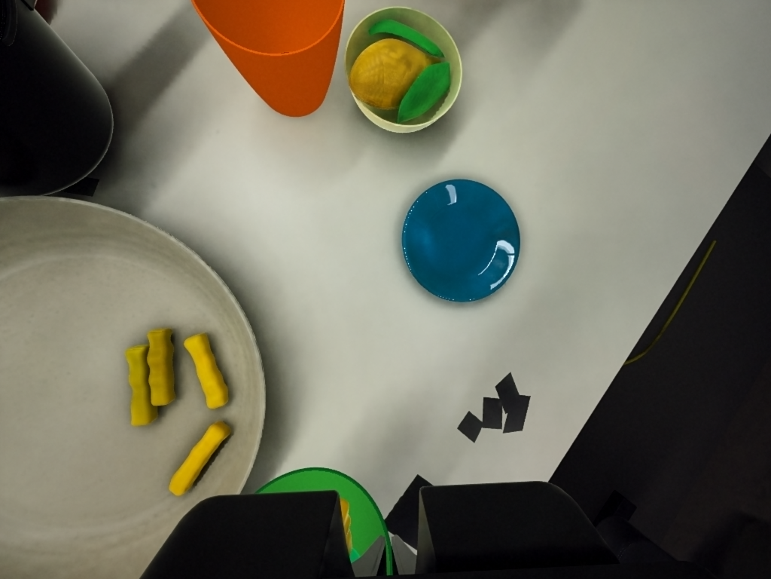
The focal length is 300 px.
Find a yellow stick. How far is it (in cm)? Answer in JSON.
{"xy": [136, 357], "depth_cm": 19.8}
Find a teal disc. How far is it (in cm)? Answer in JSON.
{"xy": [462, 240], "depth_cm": 24.7}
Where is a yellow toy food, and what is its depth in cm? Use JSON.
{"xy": [396, 64], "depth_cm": 18.2}
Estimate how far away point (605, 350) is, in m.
0.268
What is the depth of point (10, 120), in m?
0.146
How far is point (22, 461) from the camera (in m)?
0.201
